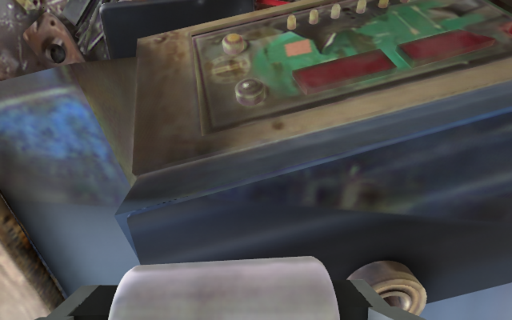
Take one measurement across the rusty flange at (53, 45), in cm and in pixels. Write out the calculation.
Actual span ≈ 4.3 cm
Endpoints: (39, 57), (70, 32)
Span in the image = √((70 - 39)² + (57 - 32)²) = 40 px
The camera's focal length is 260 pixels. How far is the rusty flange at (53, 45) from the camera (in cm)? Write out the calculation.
Distance from the camera = focal length × actual span / span in the image = 260 × 4.3 / 40 = 27.9 cm
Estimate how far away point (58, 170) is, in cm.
11.5
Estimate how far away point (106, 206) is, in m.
0.12
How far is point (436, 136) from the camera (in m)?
0.10
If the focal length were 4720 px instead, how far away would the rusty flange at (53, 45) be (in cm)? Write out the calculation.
Distance from the camera = focal length × actual span / span in the image = 4720 × 4.3 / 40 = 507.4 cm
